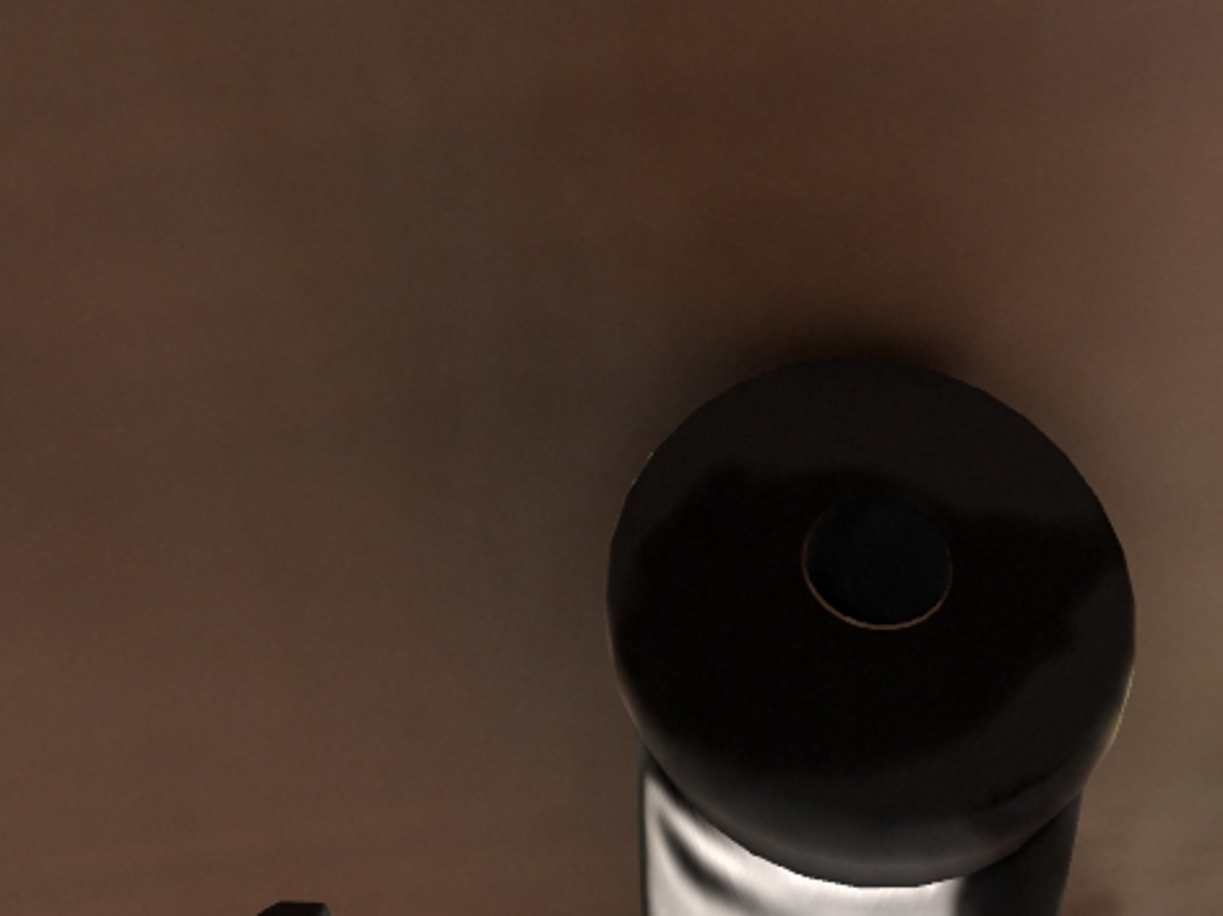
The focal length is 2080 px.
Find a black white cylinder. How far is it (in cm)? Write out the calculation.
Location: (935, 565)
Endpoints: (627, 713), (1123, 713)
Span in the image = 1123 − 627 = 496 px
Real span ≈ 2.3 cm
Distance = focal length × real span / span in the image = 2080 × 2.3 / 496 = 9.6 cm
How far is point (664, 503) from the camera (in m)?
0.102
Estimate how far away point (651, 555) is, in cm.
9.9
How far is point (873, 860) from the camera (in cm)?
9.3
